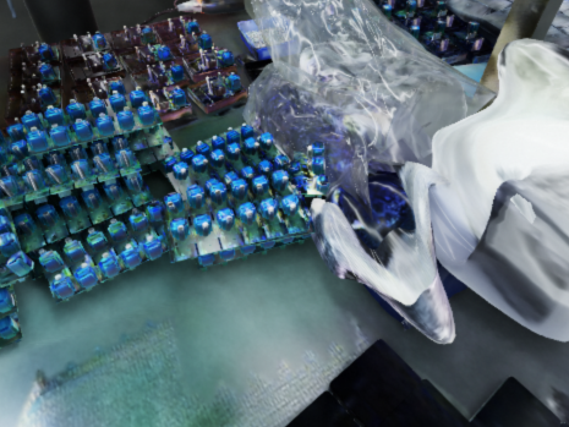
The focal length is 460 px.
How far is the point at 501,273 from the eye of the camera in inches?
21.64

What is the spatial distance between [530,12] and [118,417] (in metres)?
0.792

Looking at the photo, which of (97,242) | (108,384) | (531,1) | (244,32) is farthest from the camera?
(244,32)

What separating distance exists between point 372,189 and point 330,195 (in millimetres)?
64

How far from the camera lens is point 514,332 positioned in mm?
613

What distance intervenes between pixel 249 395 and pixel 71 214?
34.0 cm

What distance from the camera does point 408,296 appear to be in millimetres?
579

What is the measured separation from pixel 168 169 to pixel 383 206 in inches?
13.49

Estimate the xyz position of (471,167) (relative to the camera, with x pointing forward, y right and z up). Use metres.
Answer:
(0.570, 0.239, 0.059)

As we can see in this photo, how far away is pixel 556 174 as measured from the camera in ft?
1.590

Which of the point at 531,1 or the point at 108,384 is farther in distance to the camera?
the point at 531,1

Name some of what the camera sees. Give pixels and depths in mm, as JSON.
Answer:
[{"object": "large clear plastic bag", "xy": [323, 6], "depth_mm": 798}]

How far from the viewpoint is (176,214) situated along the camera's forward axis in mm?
618

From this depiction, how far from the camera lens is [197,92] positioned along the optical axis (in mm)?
895

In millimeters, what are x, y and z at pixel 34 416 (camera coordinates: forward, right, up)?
(540, -284, -232)

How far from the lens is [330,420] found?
52.1 centimetres

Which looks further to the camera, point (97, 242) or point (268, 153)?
point (268, 153)

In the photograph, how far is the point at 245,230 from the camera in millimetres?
606
